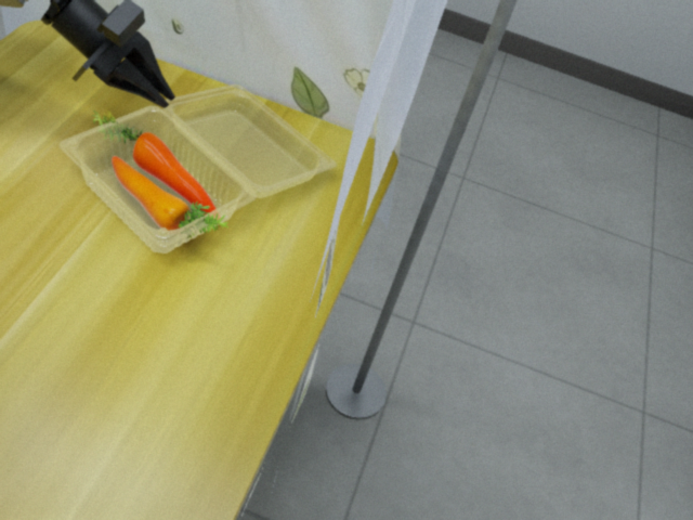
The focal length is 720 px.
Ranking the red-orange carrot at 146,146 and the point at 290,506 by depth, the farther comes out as the point at 290,506.
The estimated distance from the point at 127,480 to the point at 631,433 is 1.376m.
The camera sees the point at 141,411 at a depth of 0.711m.
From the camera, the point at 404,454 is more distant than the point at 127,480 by 0.889m.
